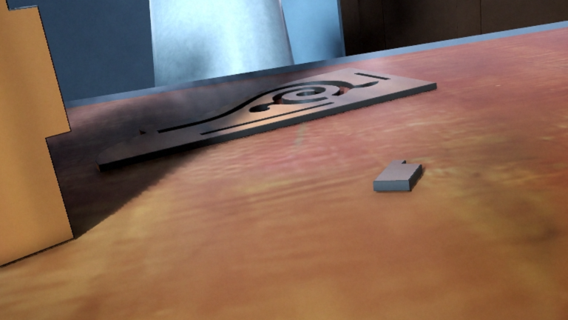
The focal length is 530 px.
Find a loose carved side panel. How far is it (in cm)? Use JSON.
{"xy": [242, 124], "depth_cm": 22.8}
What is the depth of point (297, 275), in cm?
11.1
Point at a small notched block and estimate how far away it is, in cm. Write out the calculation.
Pixel: (405, 177)
Edges: (379, 175), (420, 175)
Size in the image = 420 - 379 = 41 px
Physical size ≈ 1.2 cm
Depth = focal length · physical size / size in the image = 530 · 1.2 / 41 = 15.5 cm
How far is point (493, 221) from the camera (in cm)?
12.1
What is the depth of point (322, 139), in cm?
20.1
